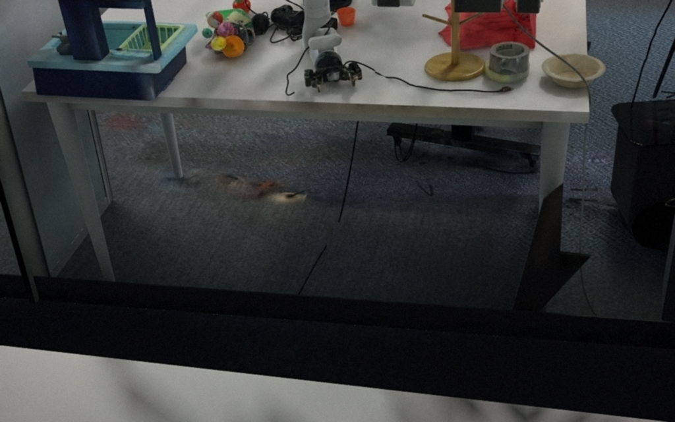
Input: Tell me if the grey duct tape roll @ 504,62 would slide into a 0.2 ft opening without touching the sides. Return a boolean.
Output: false
